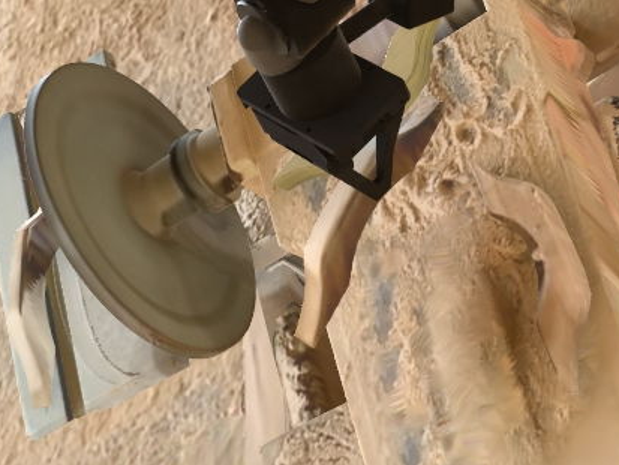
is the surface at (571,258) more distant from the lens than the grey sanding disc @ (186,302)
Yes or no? no
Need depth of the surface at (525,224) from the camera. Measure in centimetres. 139 cm or so.
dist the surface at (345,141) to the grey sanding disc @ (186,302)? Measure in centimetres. ~40 cm
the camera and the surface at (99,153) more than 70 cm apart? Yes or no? yes
